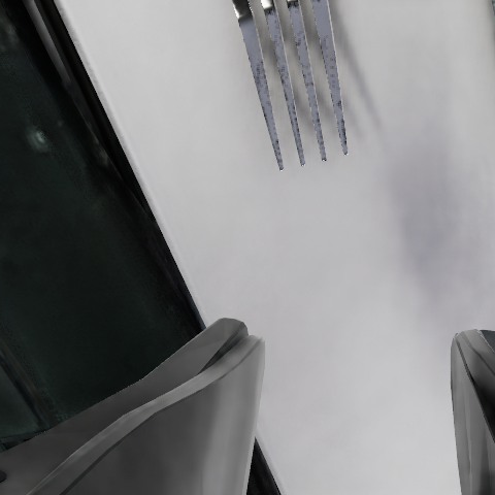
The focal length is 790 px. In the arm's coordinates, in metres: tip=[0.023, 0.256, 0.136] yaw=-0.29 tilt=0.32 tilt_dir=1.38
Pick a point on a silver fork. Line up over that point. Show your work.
Silver fork: at (246, 30)
Going straight down, the gripper lands at: (373, 94)
Offset right in the image ≈ -0.034 m
Offset up in the image ≈ 0.021 m
Image right, in the arm's axes = (cos(yaw), sin(yaw)) = (cos(-0.29), sin(-0.29)) = (0.958, -0.286)
Image up, in the arm's axes = (-sin(yaw), cos(yaw)) = (0.286, 0.958)
Move = offset right × image right + offset up × image up = -0.034 × (0.958, -0.286) + 0.021 × (0.286, 0.958) = (-0.027, 0.030) m
New position = tip + move = (0.023, 0.256) + (-0.027, 0.030) = (-0.004, 0.286) m
Distance to move = √((-0.027)² + 0.030²) = 0.040 m
Lined up before moving (within 0.02 m)? 0.040 ≥ 0.02, so no
